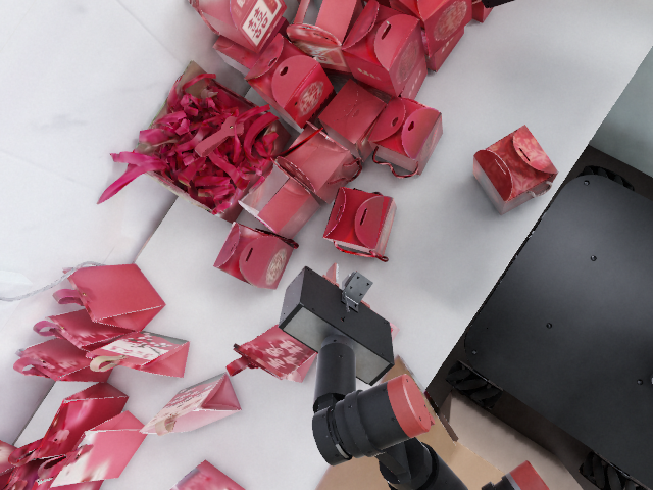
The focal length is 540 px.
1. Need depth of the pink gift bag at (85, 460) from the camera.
The camera is 90 cm from the pink gift bag at (85, 460).
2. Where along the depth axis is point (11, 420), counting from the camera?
Estimated at 107 cm.
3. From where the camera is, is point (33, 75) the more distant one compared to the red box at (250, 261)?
no
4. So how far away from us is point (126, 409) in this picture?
It's 101 cm away.
